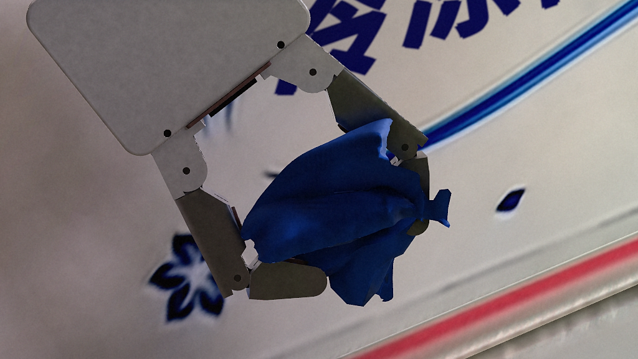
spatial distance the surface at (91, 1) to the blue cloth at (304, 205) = 0.19 meters
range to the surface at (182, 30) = 1.66 meters
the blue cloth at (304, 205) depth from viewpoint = 1.66 meters
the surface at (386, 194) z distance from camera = 1.67 meters
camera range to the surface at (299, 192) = 1.66 meters
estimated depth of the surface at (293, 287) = 1.70 meters
